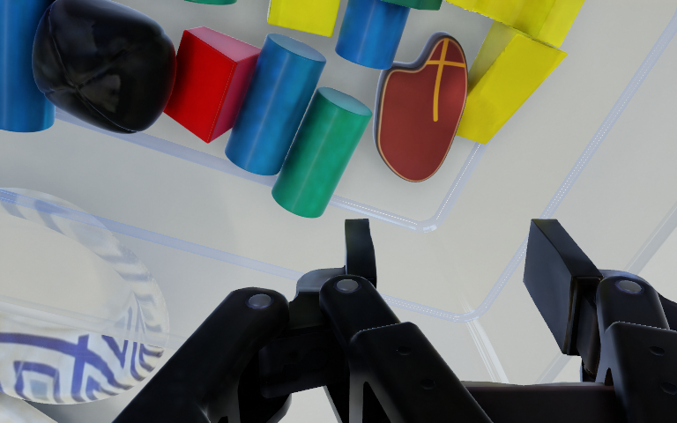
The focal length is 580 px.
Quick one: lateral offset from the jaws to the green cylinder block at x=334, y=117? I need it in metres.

0.034 metres to the left

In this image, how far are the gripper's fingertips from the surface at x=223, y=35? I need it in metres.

Approx. 0.153 metres

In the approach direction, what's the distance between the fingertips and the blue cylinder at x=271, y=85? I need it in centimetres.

Approx. 10.0 centimetres

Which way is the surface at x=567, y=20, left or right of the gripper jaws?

Right

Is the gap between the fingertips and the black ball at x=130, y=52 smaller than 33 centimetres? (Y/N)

Y

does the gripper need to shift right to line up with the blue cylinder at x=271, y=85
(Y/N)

N

